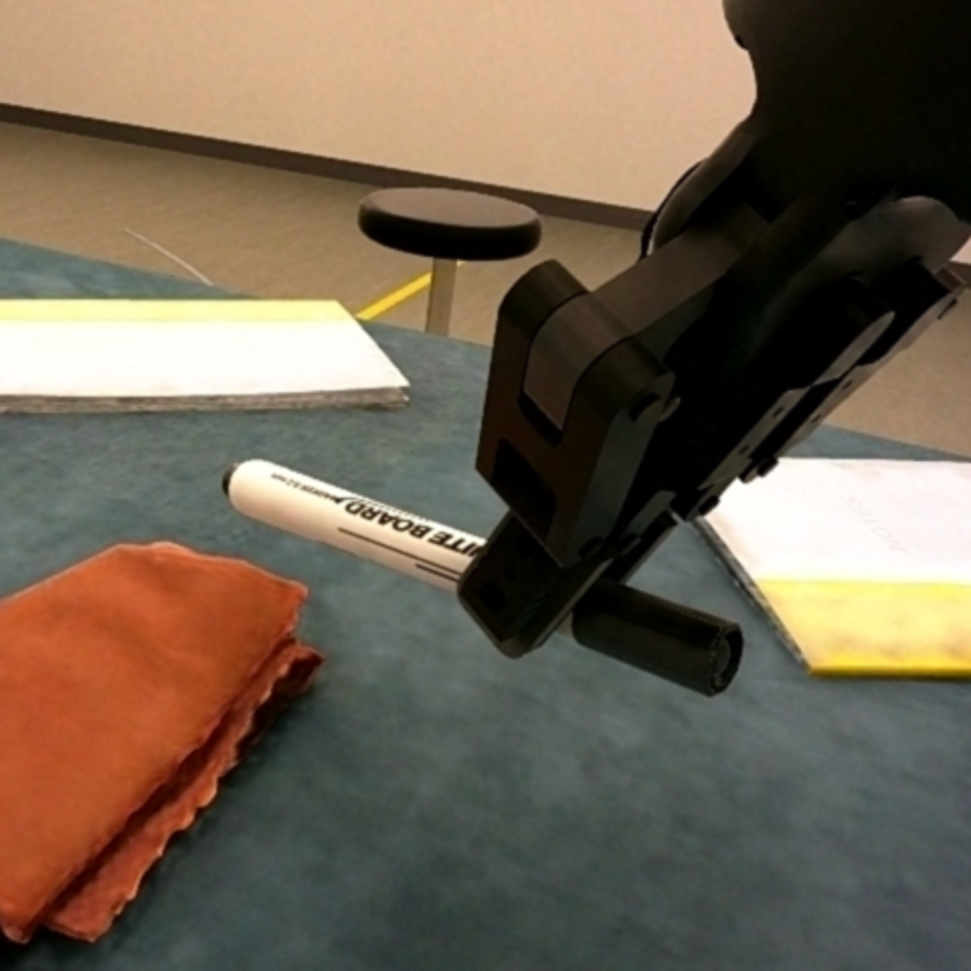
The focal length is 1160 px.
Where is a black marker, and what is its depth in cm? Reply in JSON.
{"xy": [340, 512], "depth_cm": 28.9}
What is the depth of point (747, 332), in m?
0.171
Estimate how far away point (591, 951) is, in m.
0.250
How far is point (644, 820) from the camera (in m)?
0.289
